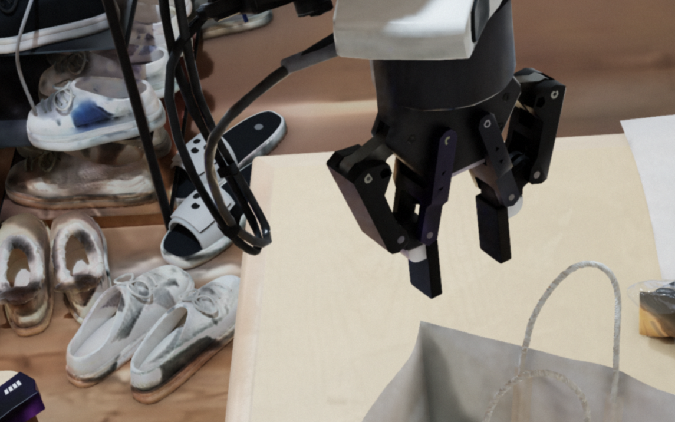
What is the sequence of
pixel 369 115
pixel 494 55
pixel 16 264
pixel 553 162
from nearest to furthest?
pixel 494 55 → pixel 553 162 → pixel 16 264 → pixel 369 115

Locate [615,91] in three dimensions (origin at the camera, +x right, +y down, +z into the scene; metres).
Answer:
(0.487, -0.210, 2.737)

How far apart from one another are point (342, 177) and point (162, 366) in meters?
1.582

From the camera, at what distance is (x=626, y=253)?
1420mm

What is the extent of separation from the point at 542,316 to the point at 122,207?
1.351m

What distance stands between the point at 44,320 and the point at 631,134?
1250mm

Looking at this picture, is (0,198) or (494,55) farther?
(0,198)

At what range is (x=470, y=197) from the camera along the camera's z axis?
1.494m

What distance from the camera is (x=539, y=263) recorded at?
142.5 centimetres

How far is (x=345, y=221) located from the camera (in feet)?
4.893

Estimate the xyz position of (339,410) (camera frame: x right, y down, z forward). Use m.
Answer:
(0.002, 0.170, 1.335)

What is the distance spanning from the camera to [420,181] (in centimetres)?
83.2

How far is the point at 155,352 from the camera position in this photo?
2.396 m

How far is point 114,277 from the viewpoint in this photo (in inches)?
100.86

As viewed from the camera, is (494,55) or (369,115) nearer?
(494,55)

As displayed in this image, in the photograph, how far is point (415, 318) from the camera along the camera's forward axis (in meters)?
1.396

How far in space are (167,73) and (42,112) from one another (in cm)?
168.5

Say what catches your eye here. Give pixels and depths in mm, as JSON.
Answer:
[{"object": "white shoe", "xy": [200, 340], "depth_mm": 2383}, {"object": "furry shoe", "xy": [29, 300], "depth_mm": 2453}]
